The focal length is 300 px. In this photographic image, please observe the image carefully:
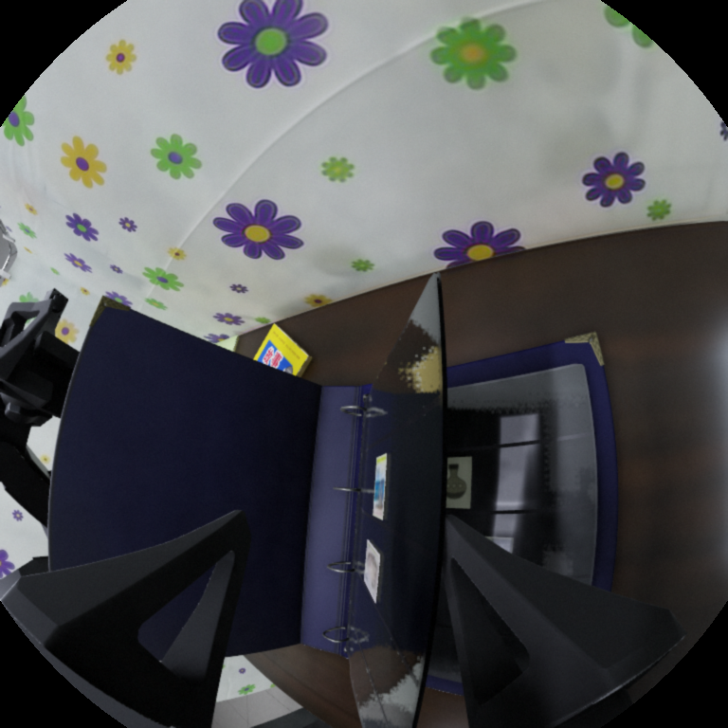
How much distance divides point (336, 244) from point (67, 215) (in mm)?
371

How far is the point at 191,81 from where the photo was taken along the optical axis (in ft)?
0.375

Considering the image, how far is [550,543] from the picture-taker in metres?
0.160

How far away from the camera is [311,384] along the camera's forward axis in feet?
1.124

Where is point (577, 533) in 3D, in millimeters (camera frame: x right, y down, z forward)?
(152, 120, 150)

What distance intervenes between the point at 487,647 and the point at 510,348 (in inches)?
9.49

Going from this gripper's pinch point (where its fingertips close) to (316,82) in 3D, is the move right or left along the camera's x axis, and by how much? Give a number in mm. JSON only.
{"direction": "left", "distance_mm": 24}

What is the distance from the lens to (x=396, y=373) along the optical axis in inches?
6.90

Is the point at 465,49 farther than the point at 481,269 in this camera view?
No

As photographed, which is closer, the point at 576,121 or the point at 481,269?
the point at 576,121

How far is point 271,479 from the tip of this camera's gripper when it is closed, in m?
0.216

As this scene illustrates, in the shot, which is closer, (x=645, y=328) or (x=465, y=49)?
(x=465, y=49)

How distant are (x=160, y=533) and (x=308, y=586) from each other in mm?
169

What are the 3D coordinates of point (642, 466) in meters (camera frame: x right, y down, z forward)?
(0.206, 0.076, 0.144)

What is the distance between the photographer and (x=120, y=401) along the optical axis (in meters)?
0.187

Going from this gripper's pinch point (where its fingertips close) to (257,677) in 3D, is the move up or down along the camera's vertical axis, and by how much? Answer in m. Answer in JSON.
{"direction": "down", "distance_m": 0.997}

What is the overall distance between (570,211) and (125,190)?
43.7cm

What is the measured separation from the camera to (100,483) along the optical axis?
157 mm

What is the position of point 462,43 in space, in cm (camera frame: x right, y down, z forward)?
(5.7, -18.7, 9.4)

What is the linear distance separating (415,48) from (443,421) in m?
0.205

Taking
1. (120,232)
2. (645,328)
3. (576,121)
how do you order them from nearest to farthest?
(576,121) < (645,328) < (120,232)

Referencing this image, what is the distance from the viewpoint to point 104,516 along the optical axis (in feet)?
0.494

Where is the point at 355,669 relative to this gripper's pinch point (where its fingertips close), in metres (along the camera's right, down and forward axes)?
(0.001, 0.180, 0.056)

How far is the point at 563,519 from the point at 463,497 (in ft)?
0.278

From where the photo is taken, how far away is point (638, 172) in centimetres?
13.3

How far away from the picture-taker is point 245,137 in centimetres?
17.2

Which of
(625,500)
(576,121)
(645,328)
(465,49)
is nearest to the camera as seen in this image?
(465,49)
